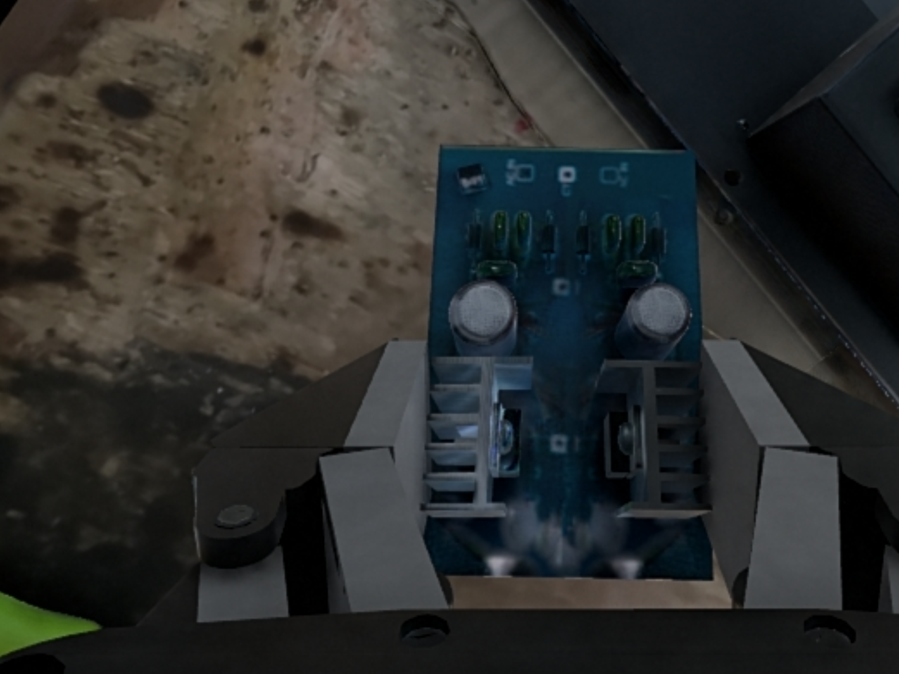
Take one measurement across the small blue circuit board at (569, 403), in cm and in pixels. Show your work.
Actual size: about 8.0 cm
Opposite edges: (566, 579), (575, 148)
Size in pixels = sqrt((575 - 566)^2 + (579 - 148)^2) = 431 px
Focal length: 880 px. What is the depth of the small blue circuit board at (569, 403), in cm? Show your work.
Distance from the camera = focal length * actual size / size in pixels = 880 * 8.0 / 431 = 16.3 cm
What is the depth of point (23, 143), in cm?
21.7
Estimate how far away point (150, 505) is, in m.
0.21
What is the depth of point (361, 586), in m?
0.08
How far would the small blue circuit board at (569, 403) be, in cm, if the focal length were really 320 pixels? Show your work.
Distance from the camera = focal length * actual size / size in pixels = 320 * 8.0 / 431 = 5.9 cm
